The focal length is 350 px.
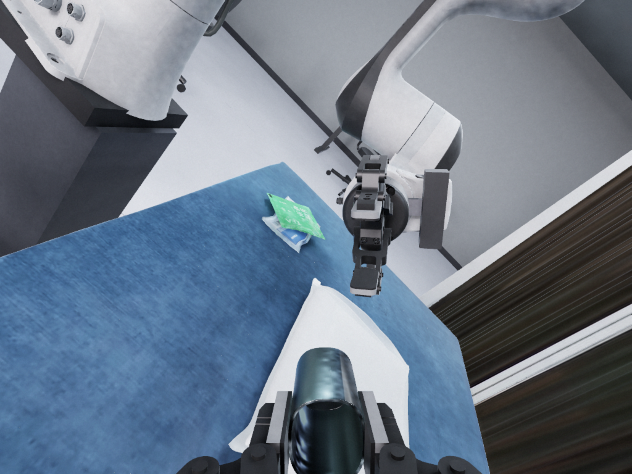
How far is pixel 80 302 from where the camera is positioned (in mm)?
263

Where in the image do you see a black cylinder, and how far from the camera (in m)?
(327, 378), 0.156 m

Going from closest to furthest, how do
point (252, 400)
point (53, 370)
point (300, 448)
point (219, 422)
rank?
point (300, 448) → point (53, 370) → point (219, 422) → point (252, 400)

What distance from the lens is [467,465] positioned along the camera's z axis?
0.377 feet

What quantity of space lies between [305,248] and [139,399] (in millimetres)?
371

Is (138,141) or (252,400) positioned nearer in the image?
(252,400)

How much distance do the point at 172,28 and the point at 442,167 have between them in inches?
14.53

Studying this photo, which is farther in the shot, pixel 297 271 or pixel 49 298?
pixel 297 271

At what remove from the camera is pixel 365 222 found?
1.119ft

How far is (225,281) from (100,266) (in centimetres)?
12.9

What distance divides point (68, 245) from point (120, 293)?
0.057 metres

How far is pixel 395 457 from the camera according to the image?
11.7cm

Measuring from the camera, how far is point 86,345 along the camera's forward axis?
0.246 meters

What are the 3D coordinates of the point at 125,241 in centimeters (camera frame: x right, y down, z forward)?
(-18.0, 0.4, 33.1)

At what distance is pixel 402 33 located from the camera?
426 mm

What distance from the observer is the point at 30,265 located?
255mm

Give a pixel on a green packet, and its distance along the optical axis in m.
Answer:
(286, 208), 0.596 m

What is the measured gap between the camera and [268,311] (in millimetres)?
411

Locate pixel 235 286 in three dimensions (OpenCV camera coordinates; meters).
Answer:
(-0.092, 0.056, 0.399)
